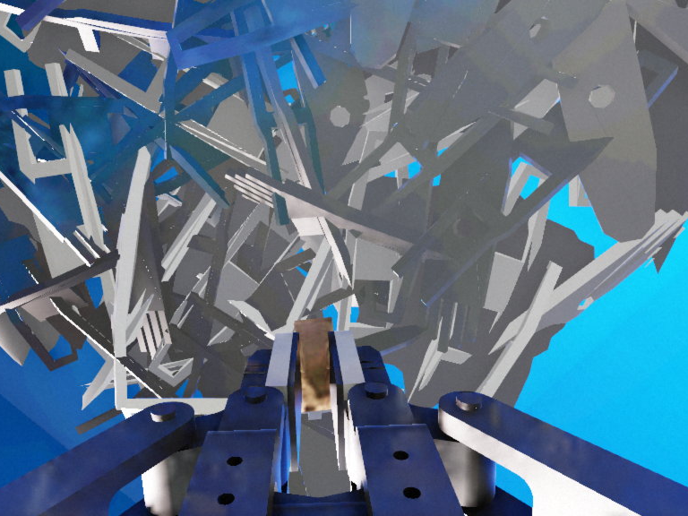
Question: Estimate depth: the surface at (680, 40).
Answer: 0.167 m

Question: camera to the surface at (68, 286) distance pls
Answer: 0.192 m

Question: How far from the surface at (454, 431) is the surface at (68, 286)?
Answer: 0.151 m

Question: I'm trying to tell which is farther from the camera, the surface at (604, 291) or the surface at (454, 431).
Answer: the surface at (604, 291)

